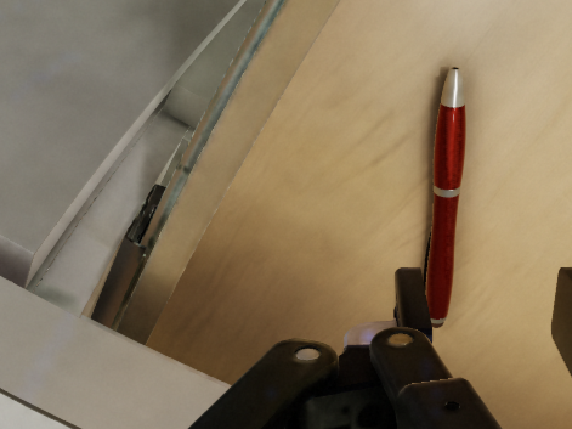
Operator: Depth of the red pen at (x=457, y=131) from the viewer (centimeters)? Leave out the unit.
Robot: 25.6
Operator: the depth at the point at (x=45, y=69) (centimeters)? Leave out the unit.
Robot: 28.0
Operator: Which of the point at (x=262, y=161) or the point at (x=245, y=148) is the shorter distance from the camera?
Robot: point at (x=245, y=148)
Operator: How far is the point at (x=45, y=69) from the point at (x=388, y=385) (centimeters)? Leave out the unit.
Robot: 23.5
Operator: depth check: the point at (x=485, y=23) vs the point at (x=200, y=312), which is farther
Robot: point at (x=200, y=312)
